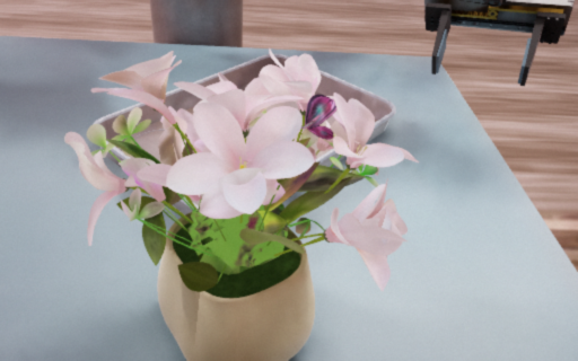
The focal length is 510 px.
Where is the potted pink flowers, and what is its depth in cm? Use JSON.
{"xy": [217, 256], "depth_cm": 33.3}
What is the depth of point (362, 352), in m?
0.384
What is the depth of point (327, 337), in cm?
39.2
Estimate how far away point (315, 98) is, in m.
0.310
